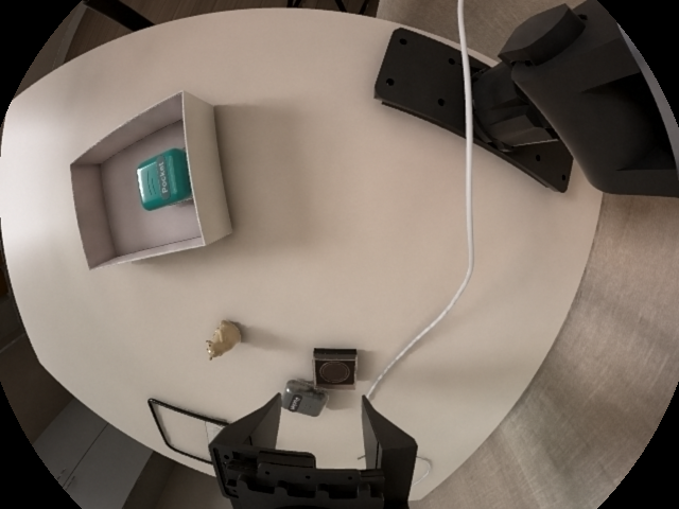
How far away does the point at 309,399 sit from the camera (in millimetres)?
225

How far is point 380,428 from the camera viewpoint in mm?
126

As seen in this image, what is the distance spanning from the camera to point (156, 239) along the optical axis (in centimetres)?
19.9

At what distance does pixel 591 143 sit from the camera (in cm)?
5.5

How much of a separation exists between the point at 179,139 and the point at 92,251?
15.1 centimetres

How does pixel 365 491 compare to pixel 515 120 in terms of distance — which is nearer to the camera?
pixel 365 491

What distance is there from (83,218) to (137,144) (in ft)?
0.314

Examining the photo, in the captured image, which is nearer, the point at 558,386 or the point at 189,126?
the point at 189,126

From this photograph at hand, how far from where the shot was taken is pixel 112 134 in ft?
0.430

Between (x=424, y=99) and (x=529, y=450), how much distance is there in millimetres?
444

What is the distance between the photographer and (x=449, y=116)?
0.151 metres

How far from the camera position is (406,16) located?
258 millimetres

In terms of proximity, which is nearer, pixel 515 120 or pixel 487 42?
pixel 515 120

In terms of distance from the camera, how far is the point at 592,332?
0.179 meters

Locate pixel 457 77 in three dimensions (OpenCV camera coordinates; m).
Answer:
(0.090, -0.134, 0.141)

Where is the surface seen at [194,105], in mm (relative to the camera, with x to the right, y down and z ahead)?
(-107, -110, 139)

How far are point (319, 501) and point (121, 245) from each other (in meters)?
0.291
